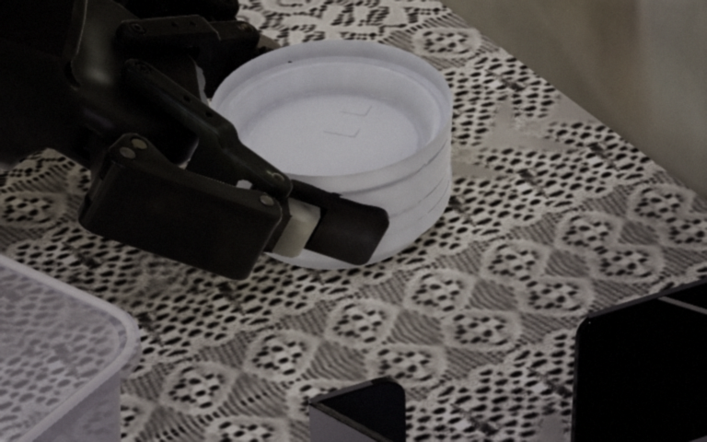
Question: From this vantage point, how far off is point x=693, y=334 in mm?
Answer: 681

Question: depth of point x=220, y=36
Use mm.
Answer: 891

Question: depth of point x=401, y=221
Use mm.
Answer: 861

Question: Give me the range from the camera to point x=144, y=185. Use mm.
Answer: 796

